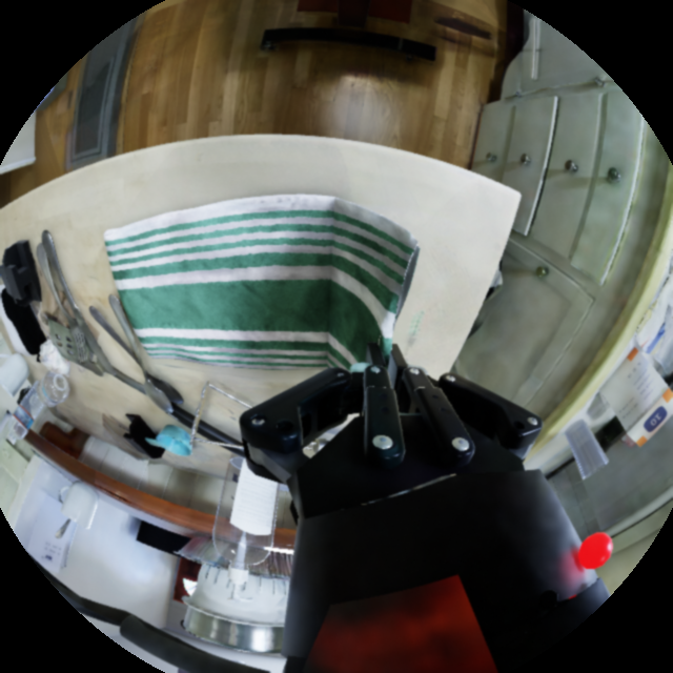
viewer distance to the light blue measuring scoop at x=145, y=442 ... 37.6 cm
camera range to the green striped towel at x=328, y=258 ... 20.4 cm
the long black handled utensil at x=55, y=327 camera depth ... 23.4 cm
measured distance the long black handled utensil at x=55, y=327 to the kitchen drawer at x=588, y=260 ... 99.5 cm
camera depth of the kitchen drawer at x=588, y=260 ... 35.1 cm
